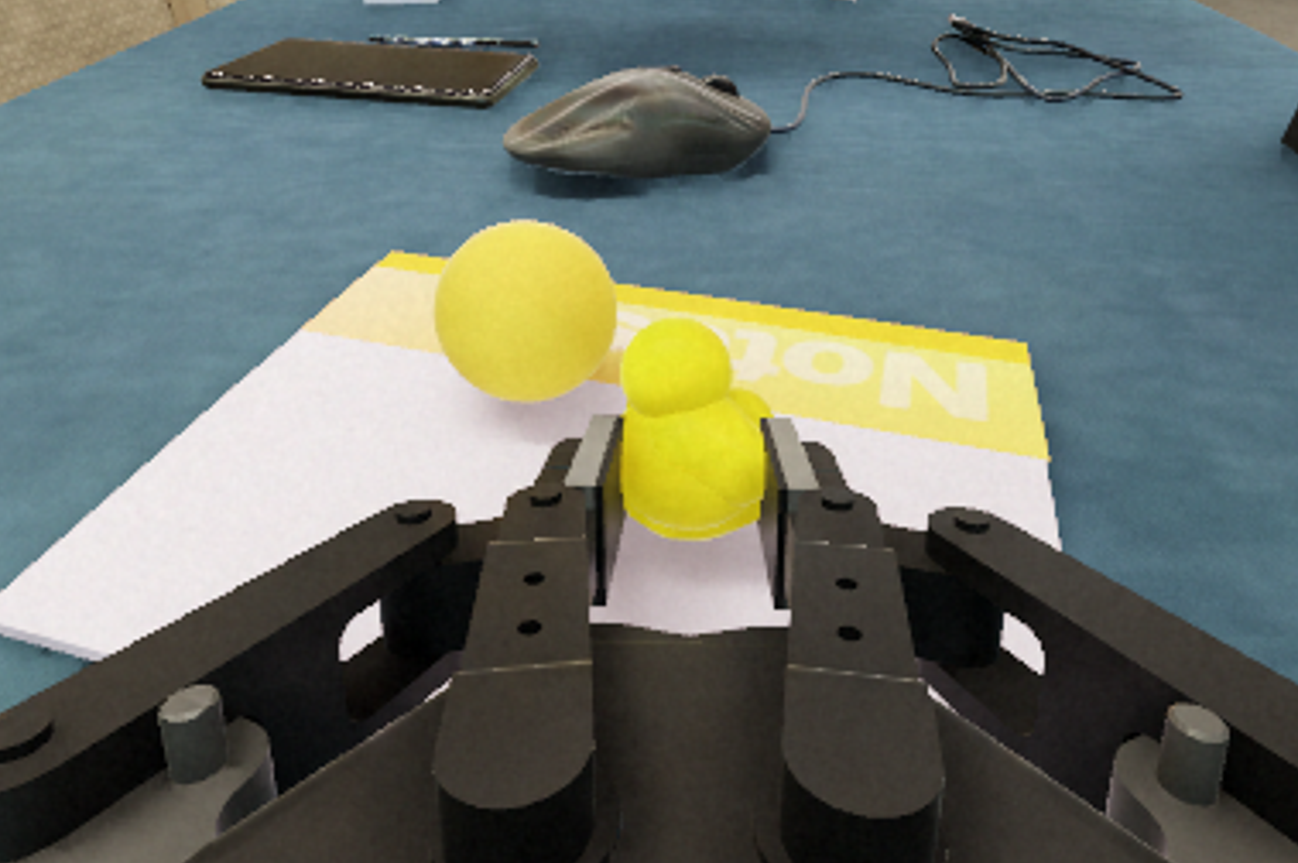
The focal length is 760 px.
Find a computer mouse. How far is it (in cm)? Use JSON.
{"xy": [727, 124], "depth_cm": 31.0}
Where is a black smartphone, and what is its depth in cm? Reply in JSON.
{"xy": [470, 80], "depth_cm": 39.9}
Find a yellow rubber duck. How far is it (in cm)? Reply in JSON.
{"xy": [690, 474], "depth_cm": 14.3}
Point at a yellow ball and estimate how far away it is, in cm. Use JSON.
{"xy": [535, 282], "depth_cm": 17.1}
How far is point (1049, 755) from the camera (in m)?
0.091
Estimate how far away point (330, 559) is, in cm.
9.8
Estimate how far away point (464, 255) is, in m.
0.178
